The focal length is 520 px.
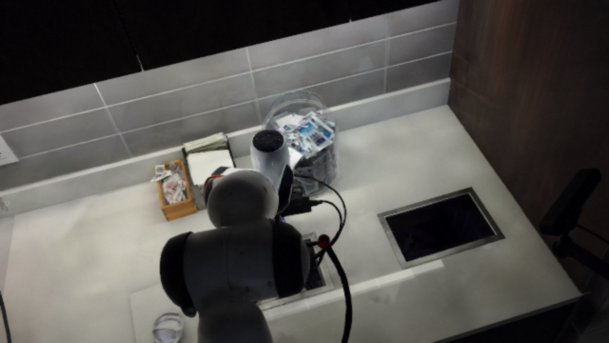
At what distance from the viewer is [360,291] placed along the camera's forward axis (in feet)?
4.317

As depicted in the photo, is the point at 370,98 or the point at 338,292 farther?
the point at 370,98

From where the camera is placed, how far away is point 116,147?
1.535 m

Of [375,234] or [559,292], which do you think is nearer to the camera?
[559,292]

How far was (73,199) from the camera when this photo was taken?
161.9cm

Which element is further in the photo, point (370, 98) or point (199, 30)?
point (370, 98)

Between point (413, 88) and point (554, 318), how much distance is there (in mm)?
773

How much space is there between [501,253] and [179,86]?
96.5 centimetres

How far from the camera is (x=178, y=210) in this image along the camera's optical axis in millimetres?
1504

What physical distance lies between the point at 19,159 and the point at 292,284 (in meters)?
1.103

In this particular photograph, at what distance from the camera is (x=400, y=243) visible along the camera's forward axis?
1835 mm

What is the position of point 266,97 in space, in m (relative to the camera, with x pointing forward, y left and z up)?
(1.547, 0.111, 0.218)

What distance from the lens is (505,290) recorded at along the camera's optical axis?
127.9cm

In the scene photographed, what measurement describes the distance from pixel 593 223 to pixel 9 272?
149.4cm

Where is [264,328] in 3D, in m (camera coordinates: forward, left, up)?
(0.706, 0.055, -0.211)

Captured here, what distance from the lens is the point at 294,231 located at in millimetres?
761

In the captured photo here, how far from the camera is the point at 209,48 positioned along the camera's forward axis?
3.283 feet
